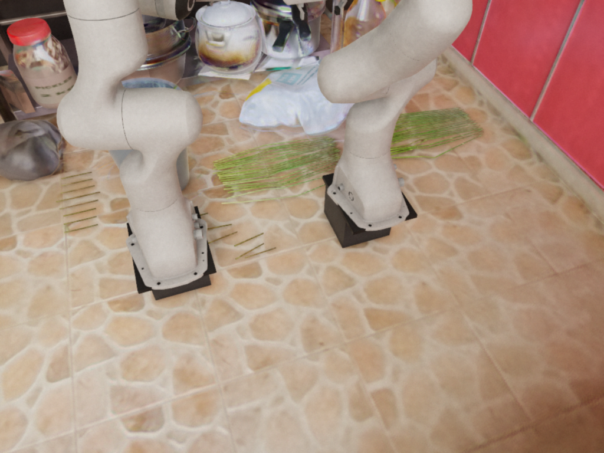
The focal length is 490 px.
The red cabinet door at pixel (x=527, y=46) has a depth from the camera of 1.49 m.
The pickle jar at pixel (x=52, y=64) is at a depth of 1.47 m.
Pixel (x=15, y=174) appears at a camera distance of 1.44 m.
In camera coordinates, pixel (x=379, y=135) has a depth of 1.07 m.
Pixel (x=519, y=77) appears at a camera distance of 1.55 m.
